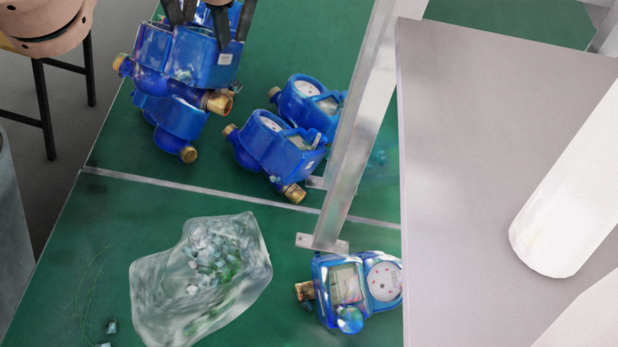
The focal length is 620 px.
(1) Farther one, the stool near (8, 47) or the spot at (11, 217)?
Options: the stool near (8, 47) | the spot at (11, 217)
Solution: the stool near (8, 47)
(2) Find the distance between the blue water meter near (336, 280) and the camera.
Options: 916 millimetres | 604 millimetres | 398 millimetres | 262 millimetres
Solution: 916 millimetres
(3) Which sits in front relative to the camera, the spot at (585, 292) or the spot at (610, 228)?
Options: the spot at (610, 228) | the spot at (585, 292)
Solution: the spot at (585, 292)
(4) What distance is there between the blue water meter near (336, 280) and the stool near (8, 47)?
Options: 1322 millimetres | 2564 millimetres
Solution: 1322 millimetres
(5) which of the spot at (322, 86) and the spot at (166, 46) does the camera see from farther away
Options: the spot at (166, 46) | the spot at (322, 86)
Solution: the spot at (322, 86)
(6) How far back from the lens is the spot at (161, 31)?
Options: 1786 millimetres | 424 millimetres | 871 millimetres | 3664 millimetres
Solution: 871 millimetres
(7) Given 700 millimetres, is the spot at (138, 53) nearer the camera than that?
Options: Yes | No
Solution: No
